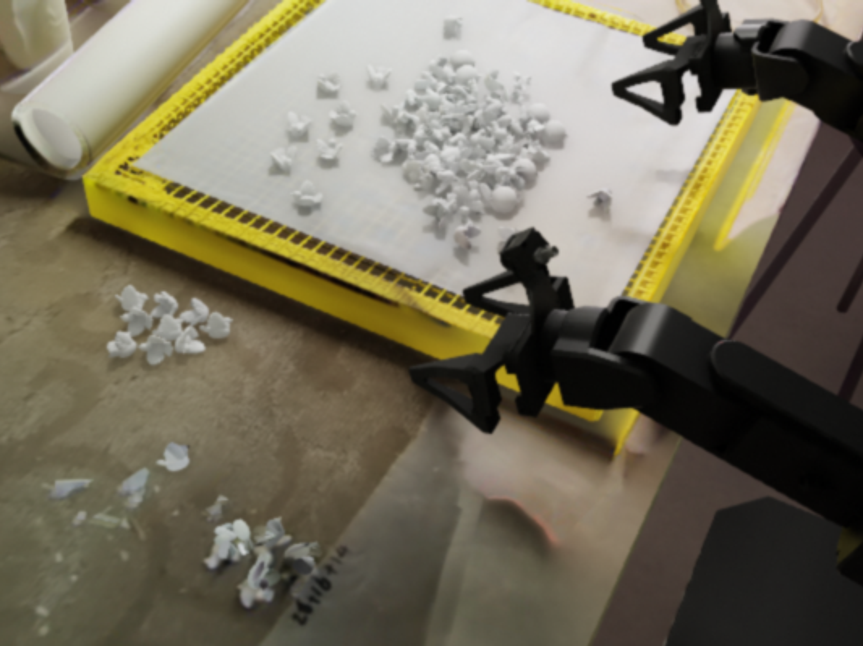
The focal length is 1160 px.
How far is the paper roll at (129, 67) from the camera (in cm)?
129.2
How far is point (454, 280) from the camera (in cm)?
119.2
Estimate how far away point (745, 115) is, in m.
1.41
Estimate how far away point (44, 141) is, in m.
1.32
